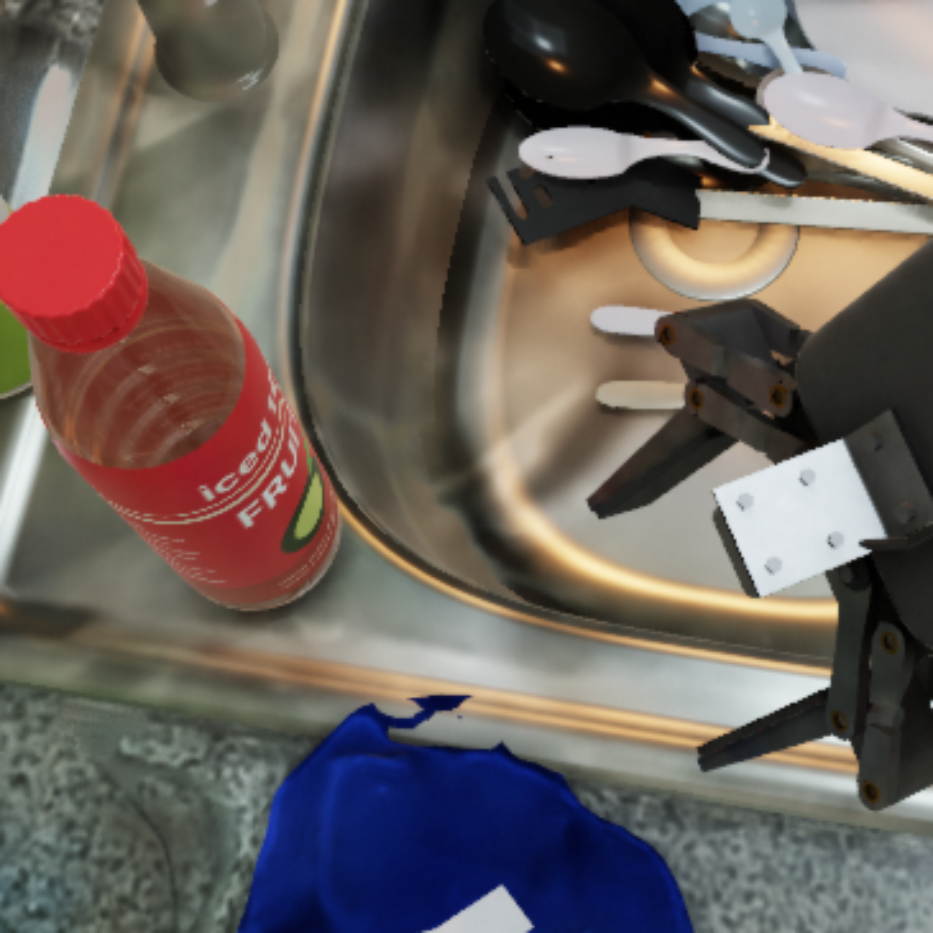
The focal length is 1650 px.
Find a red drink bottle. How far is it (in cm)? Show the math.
Pixel: (162, 407)
Opposite edges: (107, 502), (279, 386)
Size in pixels = √((279 − 107)² + (502 − 386)²) = 207 px
Physical size ≈ 5.8 cm
Distance from the camera = focal length × physical size ÷ size in pixels = 1650 × 5.8 ÷ 207 = 46.2 cm
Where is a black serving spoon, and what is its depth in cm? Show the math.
Pixel: (550, 31)
Opposite edges: (486, 11), (766, 152)
Size in pixels = √((766 − 486)² + (152 − 11)²) = 313 px
Physical size ≈ 15.4 cm
Distance from the camera = focal length × physical size ÷ size in pixels = 1650 × 15.4 ÷ 313 = 81.2 cm
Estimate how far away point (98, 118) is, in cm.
64.9
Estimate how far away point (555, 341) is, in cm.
80.4
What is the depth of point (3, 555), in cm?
59.9
